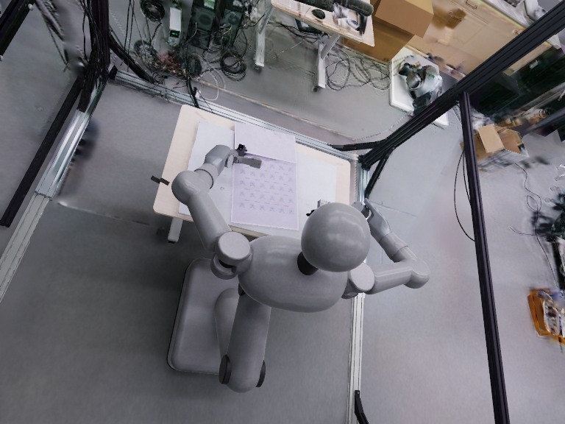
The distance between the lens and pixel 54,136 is 203 centimetres.
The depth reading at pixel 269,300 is 108 centimetres.
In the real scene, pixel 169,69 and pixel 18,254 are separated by 151 centimetres, point to point.
